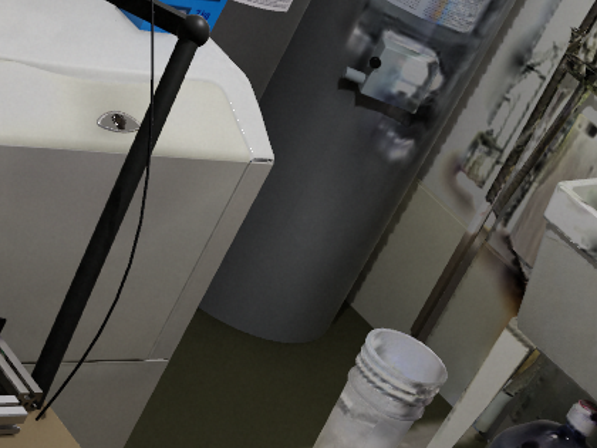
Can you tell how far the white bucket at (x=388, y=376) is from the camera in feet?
I'd say 14.2 ft.
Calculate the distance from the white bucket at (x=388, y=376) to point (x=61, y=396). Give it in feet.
Around 2.6 ft.
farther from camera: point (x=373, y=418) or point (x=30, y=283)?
Point (x=373, y=418) sits farther back.
